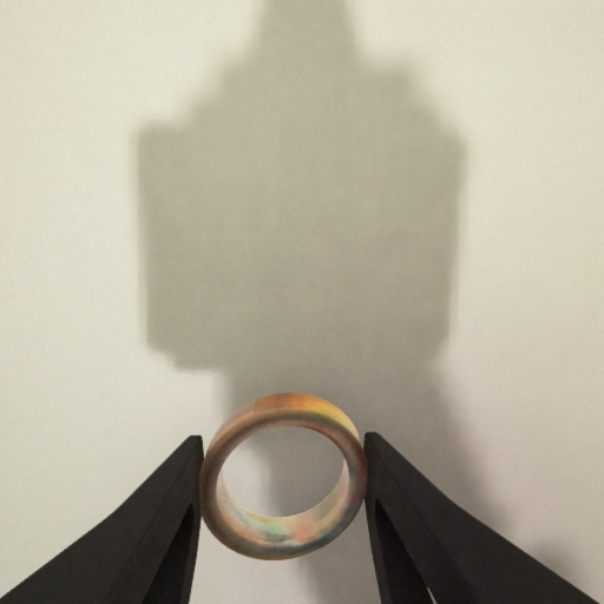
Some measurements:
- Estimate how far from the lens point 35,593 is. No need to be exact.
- 2 inches
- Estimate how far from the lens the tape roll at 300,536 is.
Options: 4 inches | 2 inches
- 4 inches
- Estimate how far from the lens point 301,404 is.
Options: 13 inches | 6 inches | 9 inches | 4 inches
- 4 inches
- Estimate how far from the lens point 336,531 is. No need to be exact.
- 4 inches
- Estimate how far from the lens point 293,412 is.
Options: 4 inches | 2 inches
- 4 inches
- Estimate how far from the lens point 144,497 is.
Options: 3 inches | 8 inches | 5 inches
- 3 inches
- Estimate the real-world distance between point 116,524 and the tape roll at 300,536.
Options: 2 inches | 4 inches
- 2 inches
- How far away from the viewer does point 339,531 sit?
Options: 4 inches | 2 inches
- 4 inches
